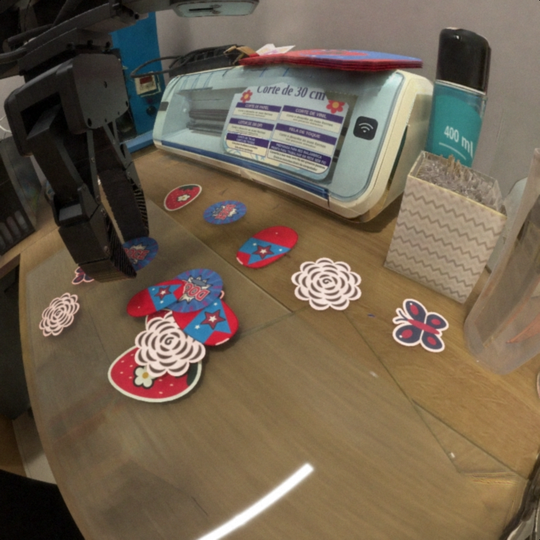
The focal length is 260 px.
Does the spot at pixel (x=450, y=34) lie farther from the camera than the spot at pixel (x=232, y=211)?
nope
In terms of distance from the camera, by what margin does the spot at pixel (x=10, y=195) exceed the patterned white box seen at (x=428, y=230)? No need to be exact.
9 cm
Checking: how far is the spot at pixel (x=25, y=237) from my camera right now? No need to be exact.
31 cm
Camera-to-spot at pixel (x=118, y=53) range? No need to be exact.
38 cm
